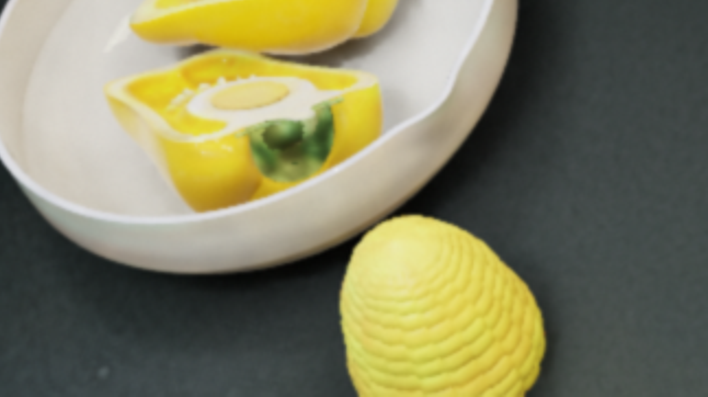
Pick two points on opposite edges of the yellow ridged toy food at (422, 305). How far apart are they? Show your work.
Physical span ≈ 3.9 cm
Opposite edges: (339, 305), (536, 305)
Apparent span = 536 − 339 = 197 px
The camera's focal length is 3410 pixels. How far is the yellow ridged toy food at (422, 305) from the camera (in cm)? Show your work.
Depth = focal length × physical span / apparent span = 3410 × 3.9 / 197 = 67.5 cm
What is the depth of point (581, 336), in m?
0.67
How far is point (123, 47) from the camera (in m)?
0.76
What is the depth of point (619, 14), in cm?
73.0
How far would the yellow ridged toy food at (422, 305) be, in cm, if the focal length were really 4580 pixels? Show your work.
Depth = focal length × physical span / apparent span = 4580 × 3.9 / 197 = 90.7 cm
